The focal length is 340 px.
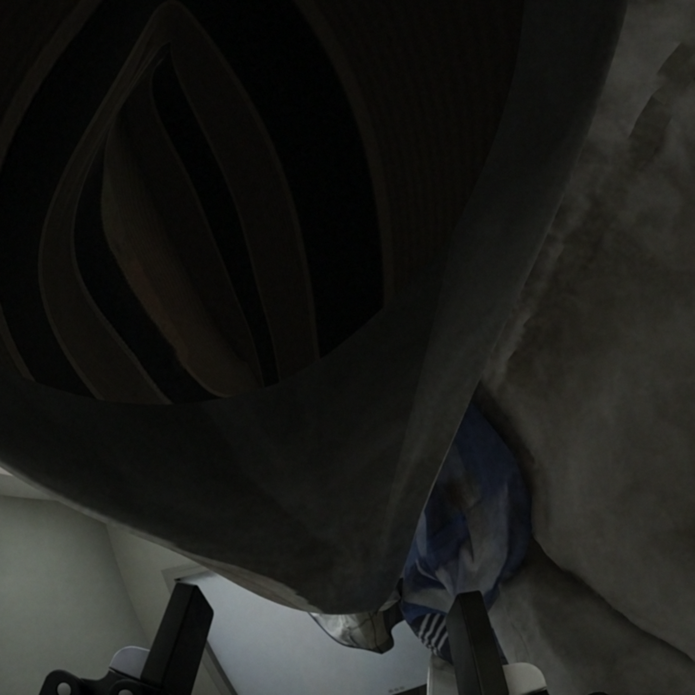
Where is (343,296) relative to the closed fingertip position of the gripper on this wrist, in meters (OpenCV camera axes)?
(0.004, -0.108, 0.100)

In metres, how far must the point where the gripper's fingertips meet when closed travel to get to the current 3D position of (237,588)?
1.762

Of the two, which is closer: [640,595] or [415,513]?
[640,595]

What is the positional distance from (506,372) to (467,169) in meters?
0.097

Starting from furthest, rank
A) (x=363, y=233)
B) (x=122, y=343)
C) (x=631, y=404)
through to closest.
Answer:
(x=122, y=343)
(x=363, y=233)
(x=631, y=404)

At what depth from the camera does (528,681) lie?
48 mm

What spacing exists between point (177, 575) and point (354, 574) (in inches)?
72.94

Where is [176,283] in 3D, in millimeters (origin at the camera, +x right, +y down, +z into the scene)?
(-212, -80, 382)

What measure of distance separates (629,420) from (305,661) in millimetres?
1876

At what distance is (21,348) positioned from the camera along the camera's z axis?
0.265 feet

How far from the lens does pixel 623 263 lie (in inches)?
2.48

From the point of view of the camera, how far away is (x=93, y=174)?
0.196 m

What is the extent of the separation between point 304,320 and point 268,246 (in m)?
0.063

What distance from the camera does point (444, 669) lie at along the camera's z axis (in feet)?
1.134

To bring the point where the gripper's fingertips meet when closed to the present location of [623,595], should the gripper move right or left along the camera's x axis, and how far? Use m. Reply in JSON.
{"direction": "right", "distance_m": 0.117}

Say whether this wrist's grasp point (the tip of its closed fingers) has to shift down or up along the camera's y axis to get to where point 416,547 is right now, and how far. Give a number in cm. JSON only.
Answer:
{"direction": "down", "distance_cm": 15.7}

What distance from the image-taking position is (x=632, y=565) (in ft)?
0.246

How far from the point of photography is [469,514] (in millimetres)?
193

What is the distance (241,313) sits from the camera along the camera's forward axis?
15.98 inches

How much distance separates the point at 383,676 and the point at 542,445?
5.883 feet

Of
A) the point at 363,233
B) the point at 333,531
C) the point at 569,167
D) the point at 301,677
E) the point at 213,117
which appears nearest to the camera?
the point at 569,167

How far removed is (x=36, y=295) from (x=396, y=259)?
168mm

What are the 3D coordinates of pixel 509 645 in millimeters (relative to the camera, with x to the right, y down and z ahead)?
(94, 174, 129)

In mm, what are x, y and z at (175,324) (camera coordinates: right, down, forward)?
(-209, -27, 378)

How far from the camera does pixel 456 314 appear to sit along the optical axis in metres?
0.025

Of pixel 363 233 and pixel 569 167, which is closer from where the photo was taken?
pixel 569 167

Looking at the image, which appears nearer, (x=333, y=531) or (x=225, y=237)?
(x=333, y=531)
